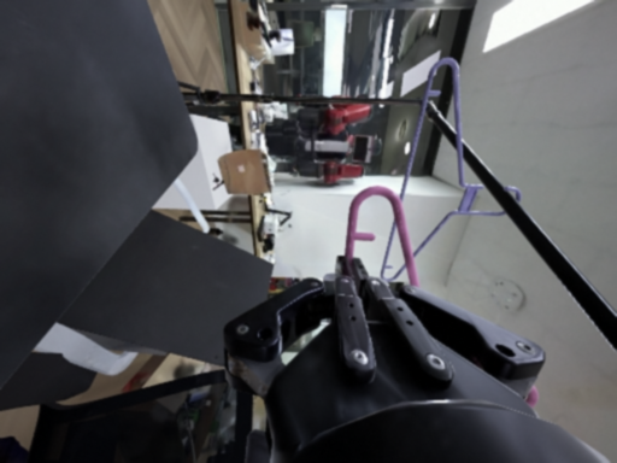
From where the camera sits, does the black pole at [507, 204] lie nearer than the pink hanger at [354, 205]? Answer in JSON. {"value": false}
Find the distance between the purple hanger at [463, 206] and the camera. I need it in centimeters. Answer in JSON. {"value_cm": 37.8}
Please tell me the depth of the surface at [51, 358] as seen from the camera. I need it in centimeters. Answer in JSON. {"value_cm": 41.8}
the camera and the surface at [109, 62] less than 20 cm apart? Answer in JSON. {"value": false}
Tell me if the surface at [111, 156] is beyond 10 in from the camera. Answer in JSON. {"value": true}
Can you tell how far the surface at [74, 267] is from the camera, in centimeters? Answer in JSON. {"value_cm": 36.8}
